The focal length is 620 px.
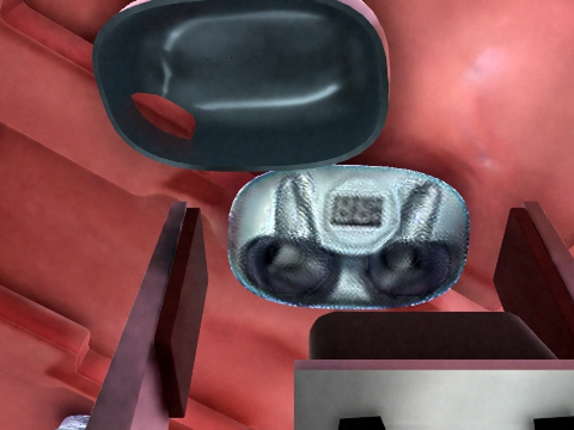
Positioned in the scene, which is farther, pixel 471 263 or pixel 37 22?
pixel 471 263

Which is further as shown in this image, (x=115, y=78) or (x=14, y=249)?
(x=14, y=249)

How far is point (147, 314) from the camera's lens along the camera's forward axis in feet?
0.377

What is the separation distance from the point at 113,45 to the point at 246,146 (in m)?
0.037

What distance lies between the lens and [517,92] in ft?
0.462

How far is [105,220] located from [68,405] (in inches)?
4.03

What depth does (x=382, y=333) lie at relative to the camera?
0.061 meters

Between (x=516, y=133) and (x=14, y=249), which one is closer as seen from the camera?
(x=516, y=133)

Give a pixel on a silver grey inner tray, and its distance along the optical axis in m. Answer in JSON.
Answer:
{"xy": [305, 229], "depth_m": 0.151}

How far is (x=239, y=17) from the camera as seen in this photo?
0.140m

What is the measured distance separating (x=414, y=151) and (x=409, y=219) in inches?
0.68

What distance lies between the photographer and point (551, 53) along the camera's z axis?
0.134m

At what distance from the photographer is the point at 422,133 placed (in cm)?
15.1

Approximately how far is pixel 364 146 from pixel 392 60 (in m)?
0.024

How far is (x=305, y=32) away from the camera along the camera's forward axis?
14.0 centimetres

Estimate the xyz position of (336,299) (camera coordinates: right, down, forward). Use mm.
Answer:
(12, 21, 154)

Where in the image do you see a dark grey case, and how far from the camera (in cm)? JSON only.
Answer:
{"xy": [309, 83], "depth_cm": 14.7}

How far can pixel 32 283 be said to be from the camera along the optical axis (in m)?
0.211

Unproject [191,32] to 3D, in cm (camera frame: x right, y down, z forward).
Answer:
(-2.2, -4.3, 14.5)
